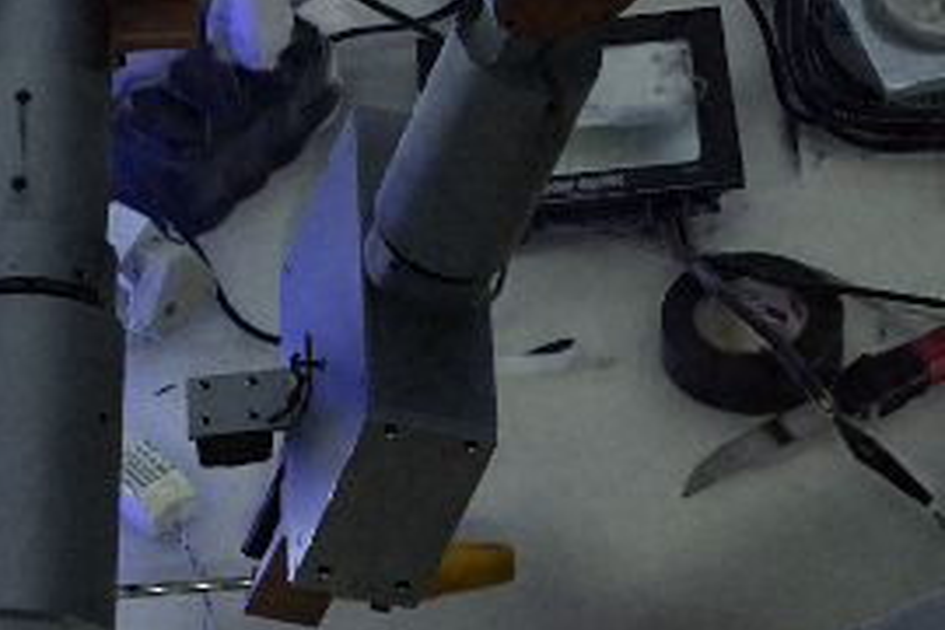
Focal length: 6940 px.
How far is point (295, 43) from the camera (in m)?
2.621
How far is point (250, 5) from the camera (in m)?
2.565
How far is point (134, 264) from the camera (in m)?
2.555
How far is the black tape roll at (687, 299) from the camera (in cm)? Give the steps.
Real span ≈ 5.7 cm
Edges: (661, 309), (773, 415)
Span in the image = √((773 - 661)² + (415 - 309)²) = 154 px
Depth = focal length × real span / span in the image = 6940 × 5.7 / 154 = 256.9 cm
